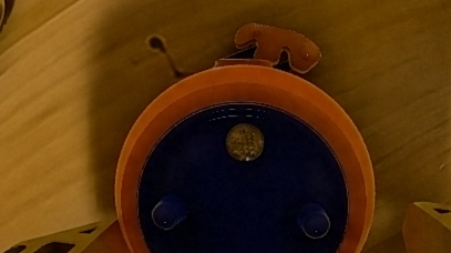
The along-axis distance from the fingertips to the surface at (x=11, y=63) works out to 5cm.
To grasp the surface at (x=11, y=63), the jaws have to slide left.
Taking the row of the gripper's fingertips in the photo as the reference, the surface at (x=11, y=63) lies above it.
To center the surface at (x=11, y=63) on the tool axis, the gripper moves 12cm left and 5cm up.
